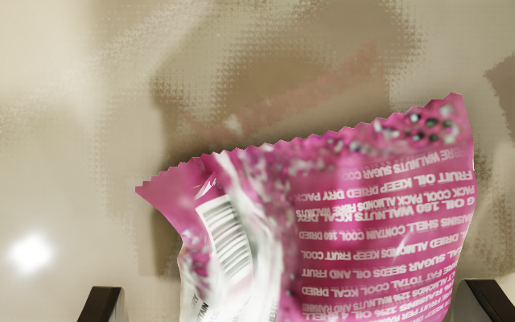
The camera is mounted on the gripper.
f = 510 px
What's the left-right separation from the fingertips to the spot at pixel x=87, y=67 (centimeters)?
Left by 4.7cm
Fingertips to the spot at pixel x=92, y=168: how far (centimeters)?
5.8cm
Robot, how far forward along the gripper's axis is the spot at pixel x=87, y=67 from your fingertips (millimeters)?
7mm
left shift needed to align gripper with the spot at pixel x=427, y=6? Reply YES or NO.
NO
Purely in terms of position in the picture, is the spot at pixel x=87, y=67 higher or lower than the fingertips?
Higher
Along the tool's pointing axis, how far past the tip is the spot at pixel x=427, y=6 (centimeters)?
0.5cm
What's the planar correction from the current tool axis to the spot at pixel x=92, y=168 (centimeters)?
Left by 4.8cm, then up by 3.1cm
